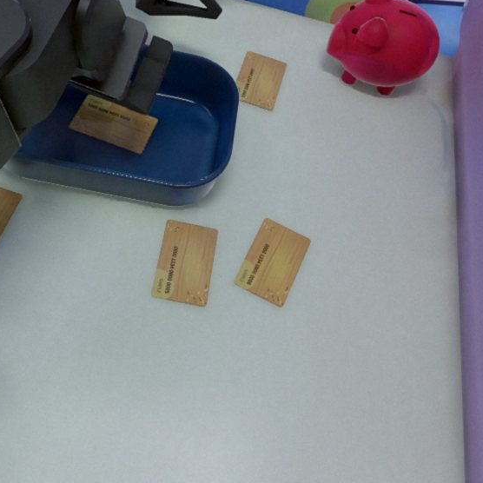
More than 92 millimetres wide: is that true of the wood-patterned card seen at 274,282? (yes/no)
No.
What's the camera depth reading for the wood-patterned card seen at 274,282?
509 millimetres.
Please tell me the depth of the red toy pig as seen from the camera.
582 millimetres.
